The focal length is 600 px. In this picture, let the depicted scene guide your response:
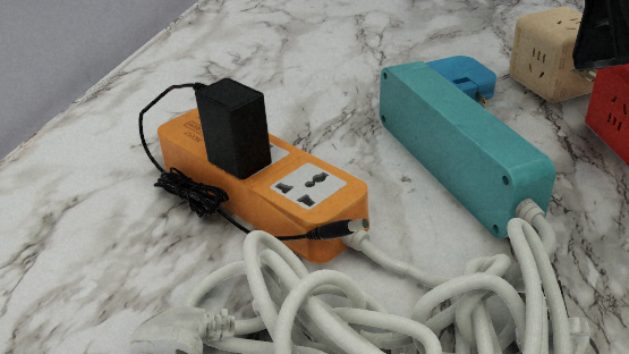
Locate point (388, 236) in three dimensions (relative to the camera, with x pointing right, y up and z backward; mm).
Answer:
(45, -36, -364)

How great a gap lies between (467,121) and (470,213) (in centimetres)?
5.8

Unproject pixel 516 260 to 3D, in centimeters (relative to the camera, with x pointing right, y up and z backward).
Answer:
(11.7, -4.8, -34.1)

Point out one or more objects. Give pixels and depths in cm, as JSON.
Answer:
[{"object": "coiled white cable", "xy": [172, 330], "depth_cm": 27.3}, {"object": "black power adapter plug", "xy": [237, 156], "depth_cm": 35.5}, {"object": "teal power strip", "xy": [447, 124], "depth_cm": 37.5}]

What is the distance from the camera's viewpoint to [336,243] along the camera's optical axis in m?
0.346

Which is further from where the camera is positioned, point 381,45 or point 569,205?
point 381,45

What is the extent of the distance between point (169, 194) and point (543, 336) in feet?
0.860

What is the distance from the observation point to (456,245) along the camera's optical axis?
354mm

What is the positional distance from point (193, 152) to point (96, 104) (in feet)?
0.551

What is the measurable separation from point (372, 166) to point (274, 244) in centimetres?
12.9

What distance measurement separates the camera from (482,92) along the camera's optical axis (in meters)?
0.484

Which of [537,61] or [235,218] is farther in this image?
[537,61]

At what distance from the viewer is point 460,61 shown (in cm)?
51.4

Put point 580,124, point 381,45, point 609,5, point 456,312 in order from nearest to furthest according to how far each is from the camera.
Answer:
1. point 456,312
2. point 609,5
3. point 580,124
4. point 381,45

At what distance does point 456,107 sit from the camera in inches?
15.20

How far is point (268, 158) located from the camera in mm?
373

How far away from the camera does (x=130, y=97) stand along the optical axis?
52.7 cm

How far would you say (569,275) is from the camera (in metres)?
0.329
